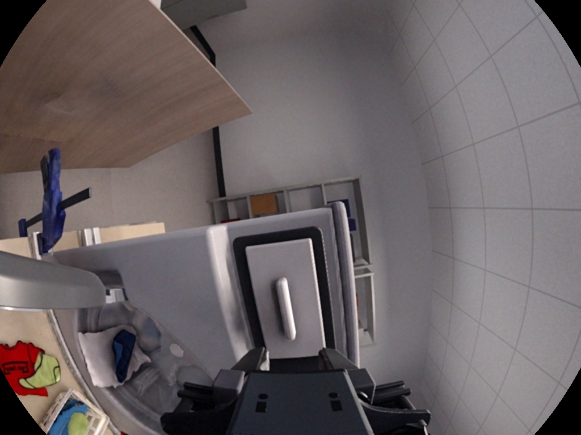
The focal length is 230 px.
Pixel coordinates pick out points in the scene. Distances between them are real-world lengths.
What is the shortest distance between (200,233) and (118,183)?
4.848 feet

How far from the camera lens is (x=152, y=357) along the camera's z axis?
286mm

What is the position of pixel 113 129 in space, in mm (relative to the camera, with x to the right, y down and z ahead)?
(-731, -363, 681)

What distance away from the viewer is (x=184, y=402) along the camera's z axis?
0.062 metres

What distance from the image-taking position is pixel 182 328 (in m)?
0.163

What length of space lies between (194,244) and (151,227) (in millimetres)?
516

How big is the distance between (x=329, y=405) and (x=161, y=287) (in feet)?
0.568

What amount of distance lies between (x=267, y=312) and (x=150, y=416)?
0.329 m

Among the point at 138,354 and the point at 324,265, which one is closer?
the point at 324,265

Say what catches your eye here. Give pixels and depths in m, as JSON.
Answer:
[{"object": "grey laundry machine door", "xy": [63, 281], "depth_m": 0.069}, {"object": "dark blue clothes", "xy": [121, 341], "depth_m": 0.265}, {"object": "clamp", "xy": [50, 180], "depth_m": 0.181}]

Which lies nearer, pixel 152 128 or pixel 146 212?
pixel 152 128

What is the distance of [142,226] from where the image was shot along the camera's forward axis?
52.0cm

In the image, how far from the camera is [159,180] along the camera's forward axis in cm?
164.8

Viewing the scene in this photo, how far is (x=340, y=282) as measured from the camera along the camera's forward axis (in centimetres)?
16.9

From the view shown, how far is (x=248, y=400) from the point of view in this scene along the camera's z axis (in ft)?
0.123

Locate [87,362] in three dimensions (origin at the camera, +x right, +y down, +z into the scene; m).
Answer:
(-0.308, 0.221, 0.189)

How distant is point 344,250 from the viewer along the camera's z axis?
16.4 centimetres

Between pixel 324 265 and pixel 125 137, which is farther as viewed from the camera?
pixel 125 137
